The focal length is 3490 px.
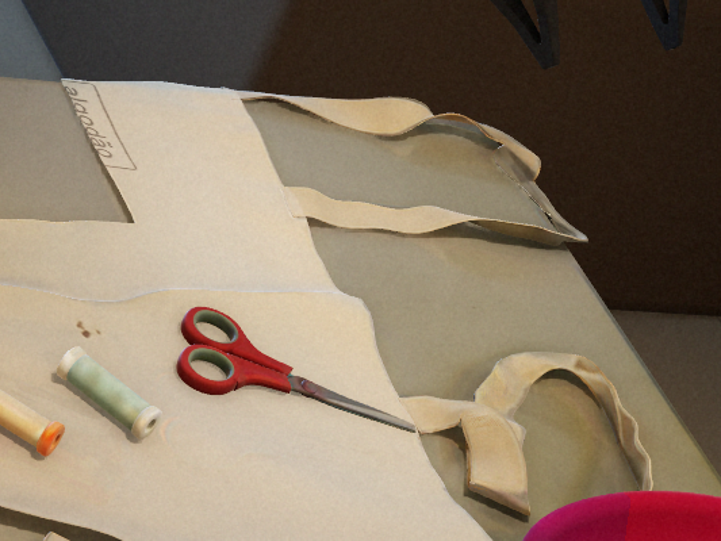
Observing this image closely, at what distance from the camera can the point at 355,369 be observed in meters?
1.860

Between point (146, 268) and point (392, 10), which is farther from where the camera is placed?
point (392, 10)

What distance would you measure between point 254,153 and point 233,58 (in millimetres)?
1269

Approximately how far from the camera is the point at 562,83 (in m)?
3.368

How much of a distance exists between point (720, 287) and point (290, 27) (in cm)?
68.1

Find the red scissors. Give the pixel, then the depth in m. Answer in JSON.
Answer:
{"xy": [260, 372], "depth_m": 1.809}

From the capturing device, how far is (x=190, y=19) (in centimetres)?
333.5

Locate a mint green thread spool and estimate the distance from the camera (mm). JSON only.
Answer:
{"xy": [135, 406], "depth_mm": 1729}

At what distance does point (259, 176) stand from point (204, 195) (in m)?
0.050

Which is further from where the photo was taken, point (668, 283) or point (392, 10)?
point (668, 283)

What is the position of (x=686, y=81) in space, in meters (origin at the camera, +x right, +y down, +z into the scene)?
(0.321, -0.186, 3.434)

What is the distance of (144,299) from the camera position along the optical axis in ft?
6.003

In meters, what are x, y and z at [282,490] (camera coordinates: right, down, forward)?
(-0.039, 0.110, 1.748)

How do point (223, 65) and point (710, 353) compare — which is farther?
point (710, 353)

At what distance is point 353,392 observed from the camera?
1.842 metres

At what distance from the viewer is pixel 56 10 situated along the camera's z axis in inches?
140.88

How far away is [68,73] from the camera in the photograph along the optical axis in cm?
354.8

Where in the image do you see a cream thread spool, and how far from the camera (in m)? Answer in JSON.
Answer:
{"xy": [34, 434], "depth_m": 1.687}

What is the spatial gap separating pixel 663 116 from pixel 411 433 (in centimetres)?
166.0

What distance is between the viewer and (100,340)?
1.792 metres
